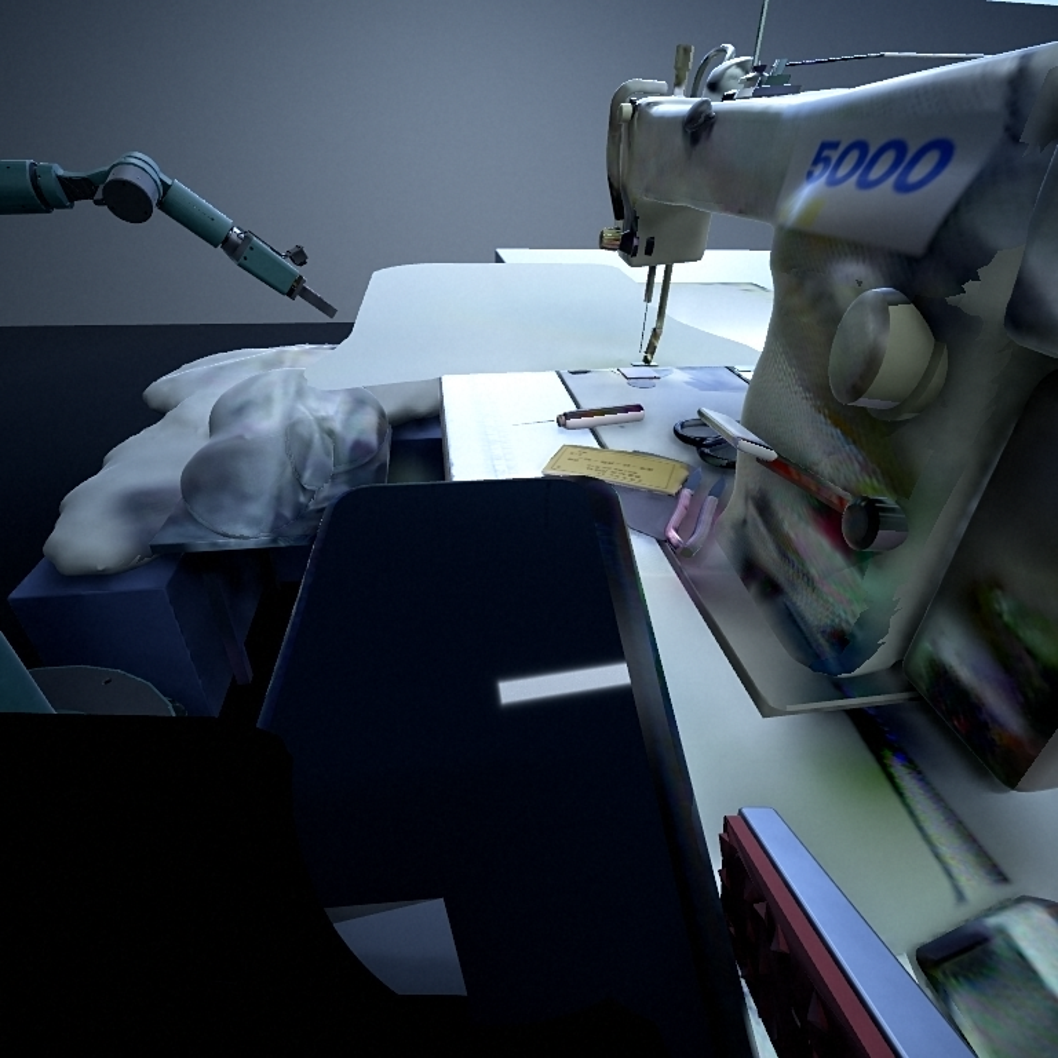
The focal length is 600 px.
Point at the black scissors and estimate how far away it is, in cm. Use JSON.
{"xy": [712, 445], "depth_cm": 42.0}
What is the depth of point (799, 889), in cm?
6.7
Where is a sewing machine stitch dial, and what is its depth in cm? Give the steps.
Position in the image: (882, 334)
Endpoints: (836, 331), (944, 380)
Size in the image = √((944 - 836)² + (380 - 331)²) = 119 px
Physical size ≈ 4.1 cm
Depth = focal length × physical size / size in the image = 600 × 4.1 / 119 = 20.7 cm
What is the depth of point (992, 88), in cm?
17.2
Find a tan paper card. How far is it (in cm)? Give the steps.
Position in the image: (623, 474)
Endpoints: (552, 456), (687, 480)
Size in the image = √((687 - 552)² + (480 - 456)²) = 137 px
Physical size ≈ 9.2 cm
Depth = focal length × physical size / size in the image = 600 × 9.2 / 137 = 40.3 cm
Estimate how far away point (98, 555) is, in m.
0.922
